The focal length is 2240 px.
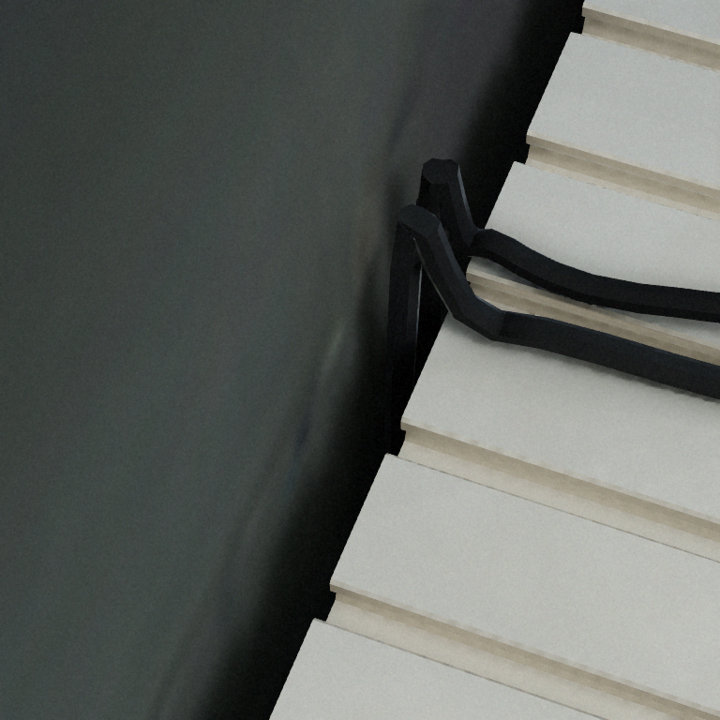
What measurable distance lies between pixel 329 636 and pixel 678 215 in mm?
126

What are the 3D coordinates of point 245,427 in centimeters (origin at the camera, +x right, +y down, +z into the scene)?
(-2.2, 1.3, 42.7)

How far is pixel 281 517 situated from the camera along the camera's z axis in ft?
1.571

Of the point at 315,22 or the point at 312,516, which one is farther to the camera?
the point at 312,516

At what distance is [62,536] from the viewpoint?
1.126 ft

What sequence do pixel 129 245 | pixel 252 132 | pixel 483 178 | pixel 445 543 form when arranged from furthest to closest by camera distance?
pixel 483 178, pixel 445 543, pixel 252 132, pixel 129 245

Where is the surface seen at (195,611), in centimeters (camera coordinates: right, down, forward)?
(-3.2, 4.9, 43.4)

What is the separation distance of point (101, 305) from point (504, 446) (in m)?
0.152

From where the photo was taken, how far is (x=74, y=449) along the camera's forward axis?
33.6 centimetres

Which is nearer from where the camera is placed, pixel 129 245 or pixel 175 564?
pixel 129 245

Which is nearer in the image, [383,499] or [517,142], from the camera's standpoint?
[383,499]

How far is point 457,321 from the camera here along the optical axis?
1.569 ft

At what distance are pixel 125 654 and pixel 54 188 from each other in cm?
12.4

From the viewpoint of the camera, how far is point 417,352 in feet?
1.725

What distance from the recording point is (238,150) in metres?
0.369

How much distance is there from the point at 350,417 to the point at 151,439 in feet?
0.478

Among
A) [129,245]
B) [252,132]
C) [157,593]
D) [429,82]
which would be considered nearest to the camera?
[129,245]

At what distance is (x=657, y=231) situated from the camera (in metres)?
0.489

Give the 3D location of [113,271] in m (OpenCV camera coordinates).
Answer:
(-0.036, -0.013, 0.329)

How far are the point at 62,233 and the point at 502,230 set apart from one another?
0.656 ft

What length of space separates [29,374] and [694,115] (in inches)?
9.38

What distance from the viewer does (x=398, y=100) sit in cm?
46.6

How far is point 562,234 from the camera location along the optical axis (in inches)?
19.27
